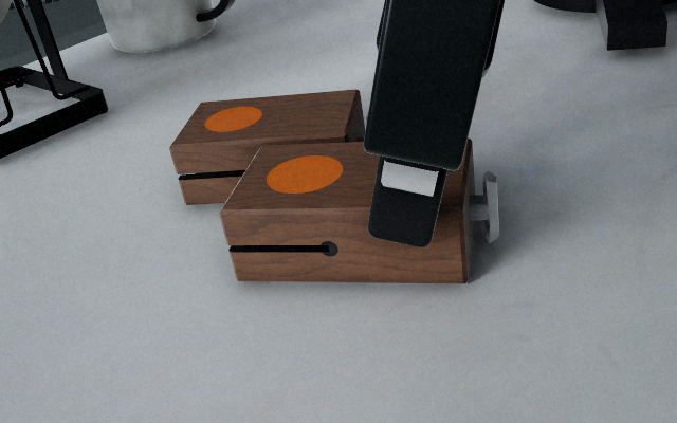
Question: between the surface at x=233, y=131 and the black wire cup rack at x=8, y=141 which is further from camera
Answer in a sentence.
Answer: Measured from the camera, the farther of the surface at x=233, y=131 and the black wire cup rack at x=8, y=141 is the black wire cup rack at x=8, y=141.

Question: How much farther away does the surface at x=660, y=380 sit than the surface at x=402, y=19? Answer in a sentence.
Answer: The offset in depth of the surface at x=660, y=380 relative to the surface at x=402, y=19 is 4.3cm.

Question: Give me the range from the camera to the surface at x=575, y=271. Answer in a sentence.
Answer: From the viewpoint of this photo, the surface at x=575, y=271 is 28.1cm away.

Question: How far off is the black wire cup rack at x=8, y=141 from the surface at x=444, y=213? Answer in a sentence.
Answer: A string stretched from the surface at x=444, y=213 to the black wire cup rack at x=8, y=141 would measure 29.5cm.

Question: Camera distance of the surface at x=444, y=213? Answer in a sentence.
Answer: The distance from the camera to the surface at x=444, y=213 comes out to 26.7cm.

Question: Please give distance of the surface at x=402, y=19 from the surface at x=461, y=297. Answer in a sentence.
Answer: In the real scene, the surface at x=402, y=19 and the surface at x=461, y=297 are separated by 12.3cm, point to point.

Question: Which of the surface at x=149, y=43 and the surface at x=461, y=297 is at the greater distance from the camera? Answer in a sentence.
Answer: Out of the surface at x=149, y=43 and the surface at x=461, y=297, the one further from the camera is the surface at x=149, y=43.

